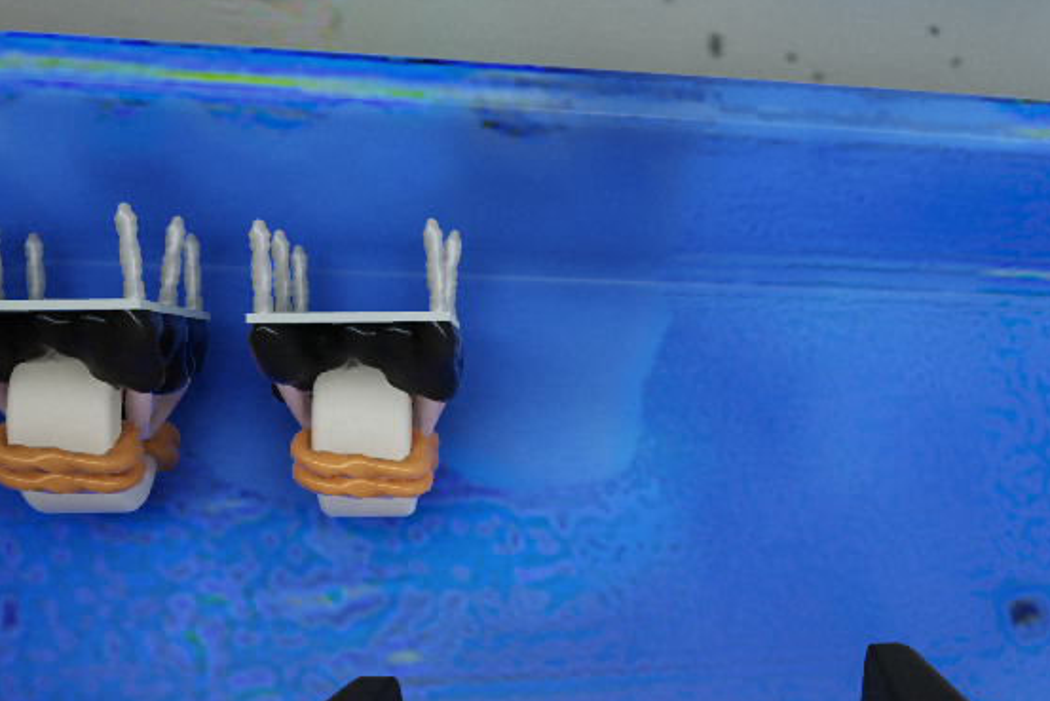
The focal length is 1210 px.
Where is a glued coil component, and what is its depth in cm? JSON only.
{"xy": [337, 378], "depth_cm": 16.1}
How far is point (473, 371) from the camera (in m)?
0.190
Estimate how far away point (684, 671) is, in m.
0.183
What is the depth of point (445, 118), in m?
0.171
